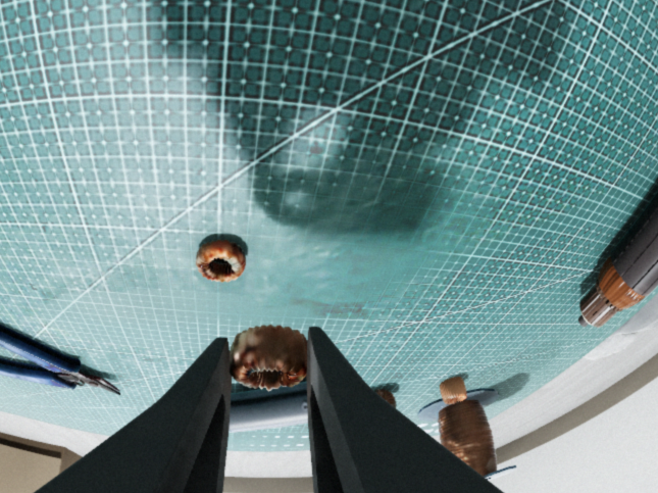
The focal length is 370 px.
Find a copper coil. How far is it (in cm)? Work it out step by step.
Location: (259, 352)
Edge pixels: (229, 357), (307, 357)
Size in the image = 307 - 229 = 78 px
Physical size ≈ 2.0 cm
Distance = focal length * physical size / size in the image = 370 * 2.0 / 78 = 9.5 cm
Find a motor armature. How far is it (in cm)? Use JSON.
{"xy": [628, 272], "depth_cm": 11.5}
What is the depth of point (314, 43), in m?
0.076
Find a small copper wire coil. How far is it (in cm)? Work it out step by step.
Location: (224, 274)
Edge pixels: (195, 260), (245, 260)
Size in the image = 245 - 195 = 50 px
Physical size ≈ 1.7 cm
Distance = focal length * physical size / size in the image = 370 * 1.7 / 50 = 12.6 cm
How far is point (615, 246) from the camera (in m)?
0.127
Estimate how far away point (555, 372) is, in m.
0.252
